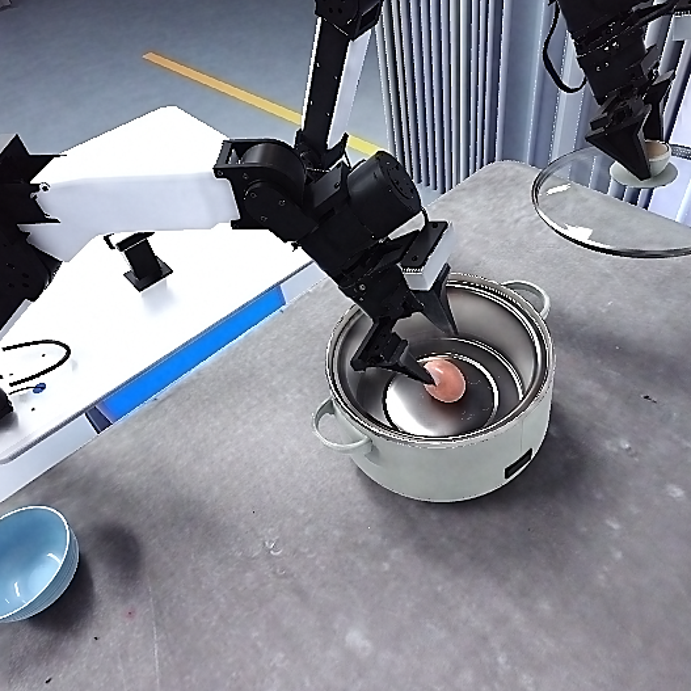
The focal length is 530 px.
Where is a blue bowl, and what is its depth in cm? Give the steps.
Pixel: (17, 581)
Endpoints: (20, 508), (20, 620)
Apparent span = 620 - 508 = 112 px
True span ≈ 11.7 cm
Depth = focal length × true span / apparent span = 530 × 11.7 / 112 = 55.4 cm
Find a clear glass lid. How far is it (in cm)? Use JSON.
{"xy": [615, 213], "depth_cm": 55.6}
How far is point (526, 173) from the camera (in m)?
0.972
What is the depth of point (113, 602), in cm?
55.7
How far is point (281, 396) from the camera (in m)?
0.707
